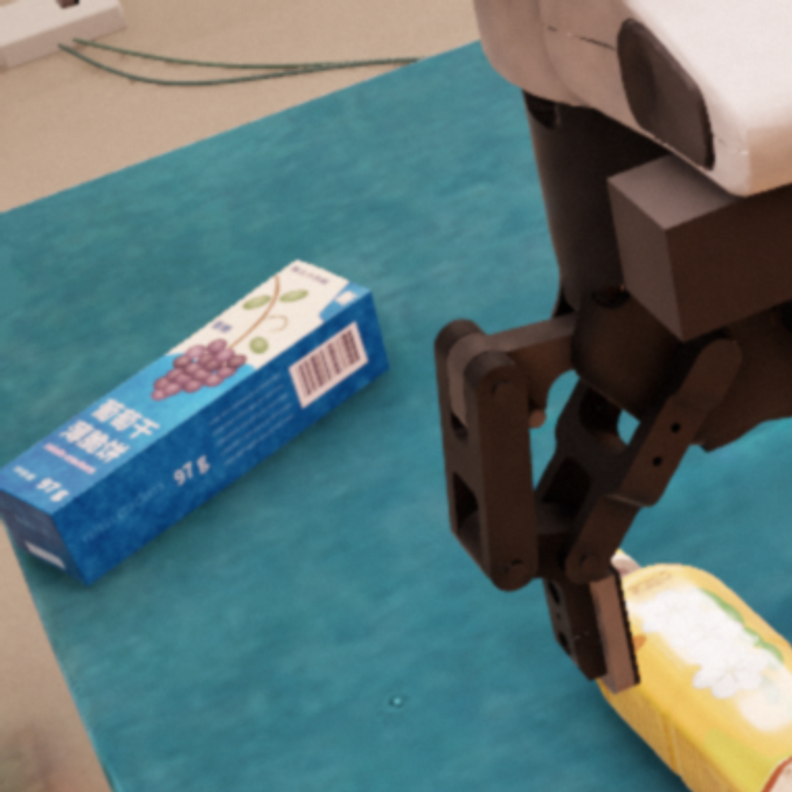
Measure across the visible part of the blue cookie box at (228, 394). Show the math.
Physical size ≈ 21.5 cm
Edges: (18, 546), (372, 292)
Size in the image = sqrt((372 - 18)^2 + (546 - 292)^2) = 436 px
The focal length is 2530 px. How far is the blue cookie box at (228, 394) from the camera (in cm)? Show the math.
Depth = focal length * physical size / size in the image = 2530 * 21.5 / 436 = 124.8 cm
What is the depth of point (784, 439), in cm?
119.4
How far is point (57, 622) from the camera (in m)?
1.17
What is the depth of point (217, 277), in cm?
137.8
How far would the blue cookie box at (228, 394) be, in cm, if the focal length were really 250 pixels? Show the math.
Depth = focal length * physical size / size in the image = 250 * 21.5 / 436 = 12.3 cm
